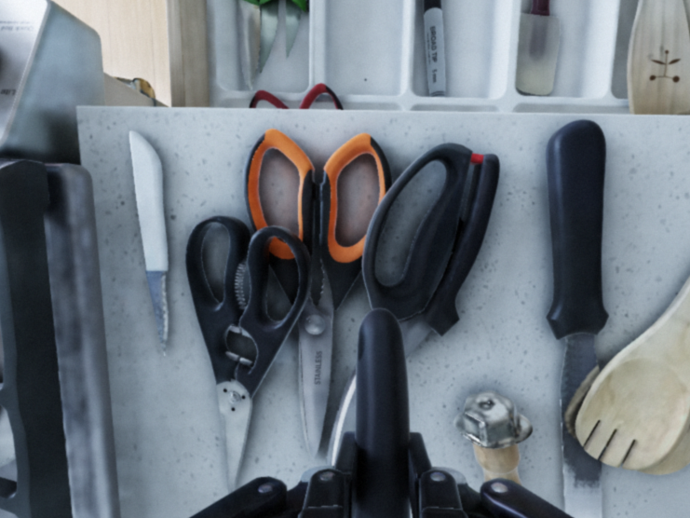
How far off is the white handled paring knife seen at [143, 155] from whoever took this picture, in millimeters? 218 mm.
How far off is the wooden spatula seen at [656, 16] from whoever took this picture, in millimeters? 275 mm.
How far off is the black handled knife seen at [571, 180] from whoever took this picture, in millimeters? 177 mm.
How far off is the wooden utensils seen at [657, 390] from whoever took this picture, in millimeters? 186 mm.
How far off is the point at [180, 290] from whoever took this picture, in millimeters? 232 mm.
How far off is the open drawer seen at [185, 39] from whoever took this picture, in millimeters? 292 mm.
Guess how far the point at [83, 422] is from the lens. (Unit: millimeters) 236 mm, roughly.
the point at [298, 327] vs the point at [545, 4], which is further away The point at [545, 4] is deeper.
